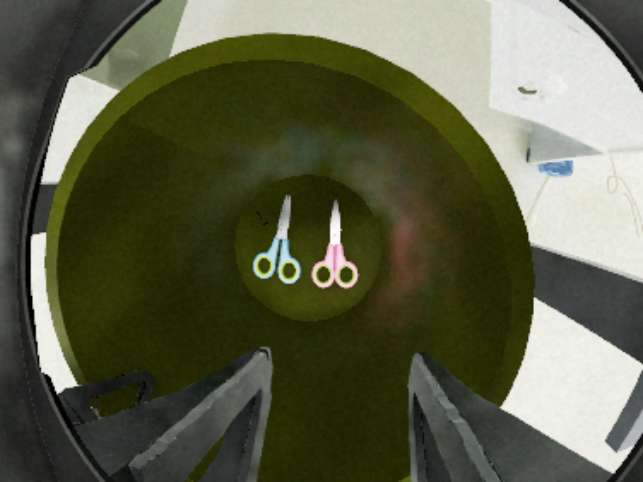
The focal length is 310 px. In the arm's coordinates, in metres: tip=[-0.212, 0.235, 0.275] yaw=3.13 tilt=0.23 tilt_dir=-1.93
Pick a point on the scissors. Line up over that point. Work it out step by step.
Scissors: at (265, 276)
Spot straight below the gripper: (337, 235)
Offset right in the image ≈ -0.101 m
Offset up in the image ≈ -0.057 m
Image right, in the arm's axes = (cos(yaw), sin(yaw)) = (cos(3.13), sin(3.13)) = (-1.000, 0.012)
Image up, in the arm's axes = (-sin(yaw), cos(yaw)) = (-0.012, -1.000)
Move = offset right × image right + offset up × image up = -0.101 × (-1.000, 0.012) + (-0.057) × (-0.012, -1.000) = (0.102, 0.056) m
Target = tip + move = (-0.212, 0.235) + (0.102, 0.056) = (-0.110, 0.291) m
Distance to move = √(0.102² + 0.056²) = 0.116 m
Lined up to begin with (within 0.02 m)? 0.116 ≥ 0.02, so no
